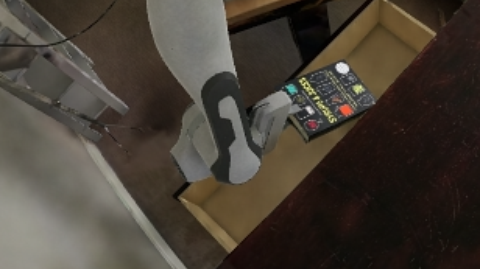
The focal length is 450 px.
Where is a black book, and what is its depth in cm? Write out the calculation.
Pixel: (329, 98)
Edges: (313, 71), (341, 127)
Apparent span = sqrt((341 - 313)^2 + (127 - 71)^2) = 63 px
Real span: about 15.3 cm
Depth = focal length * real span / apparent span = 450 * 15.3 / 63 = 109.3 cm
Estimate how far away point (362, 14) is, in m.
1.19
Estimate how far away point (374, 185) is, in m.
0.85
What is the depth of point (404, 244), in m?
0.80
